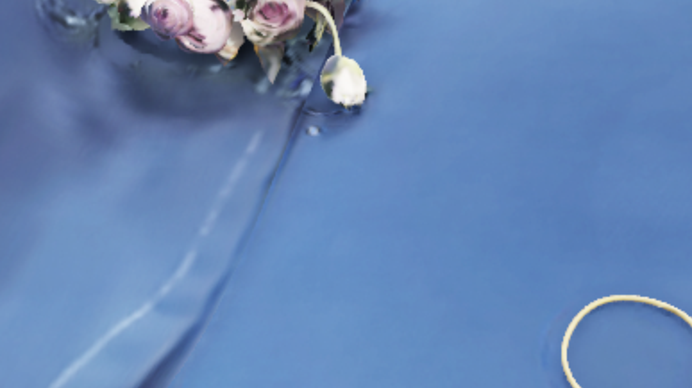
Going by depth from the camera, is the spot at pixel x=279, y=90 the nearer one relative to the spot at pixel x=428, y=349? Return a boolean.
False
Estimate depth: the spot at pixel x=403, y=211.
281mm.
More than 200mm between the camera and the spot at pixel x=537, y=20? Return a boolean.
True
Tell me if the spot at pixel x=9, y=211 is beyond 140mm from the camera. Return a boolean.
True
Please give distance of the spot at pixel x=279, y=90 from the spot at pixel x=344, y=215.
117mm.
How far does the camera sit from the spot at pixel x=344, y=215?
292mm.
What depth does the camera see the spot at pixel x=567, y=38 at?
320mm.
